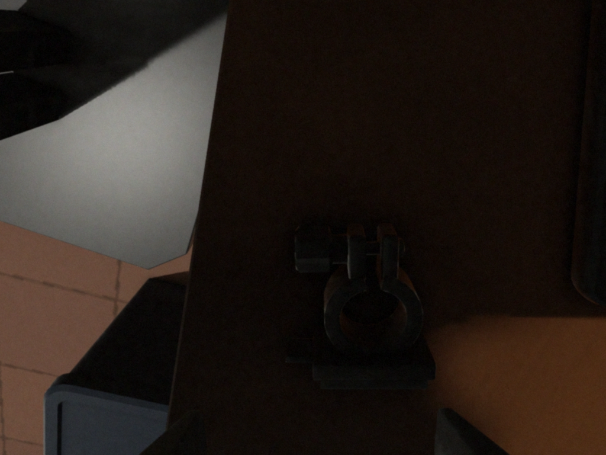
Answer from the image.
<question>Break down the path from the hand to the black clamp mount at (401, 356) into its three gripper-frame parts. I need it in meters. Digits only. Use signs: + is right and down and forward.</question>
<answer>0.023, -0.006, 0.020</answer>
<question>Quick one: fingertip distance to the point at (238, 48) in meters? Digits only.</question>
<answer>0.095</answer>
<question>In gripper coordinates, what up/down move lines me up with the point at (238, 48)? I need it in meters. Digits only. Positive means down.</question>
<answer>-0.087</answer>
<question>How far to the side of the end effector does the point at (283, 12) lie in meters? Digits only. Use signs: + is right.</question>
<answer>-0.009</answer>
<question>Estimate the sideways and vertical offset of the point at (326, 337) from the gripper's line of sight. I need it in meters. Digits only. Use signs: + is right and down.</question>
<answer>0.003, -0.006</answer>
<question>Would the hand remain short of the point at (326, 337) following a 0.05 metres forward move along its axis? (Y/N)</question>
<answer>N</answer>
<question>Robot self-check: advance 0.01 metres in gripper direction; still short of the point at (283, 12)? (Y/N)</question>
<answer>Y</answer>
